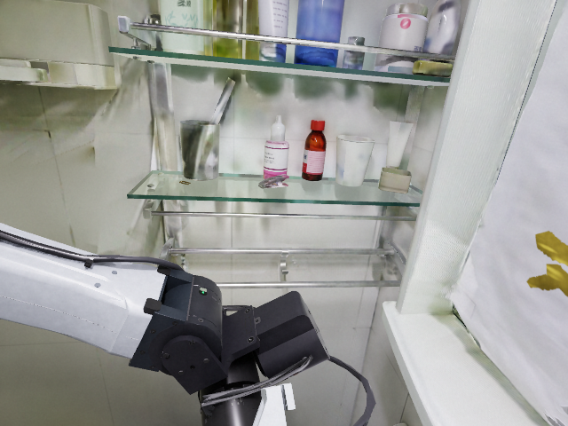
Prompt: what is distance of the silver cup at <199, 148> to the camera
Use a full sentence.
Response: The camera's distance to the silver cup at <199, 148> comes out to 483 mm.

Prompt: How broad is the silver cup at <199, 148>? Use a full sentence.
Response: A gripper closing on the silver cup at <199, 148> needs an opening of about 60 mm.

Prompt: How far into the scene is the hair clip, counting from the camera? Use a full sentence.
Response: The estimated depth of the hair clip from the camera is 499 mm.

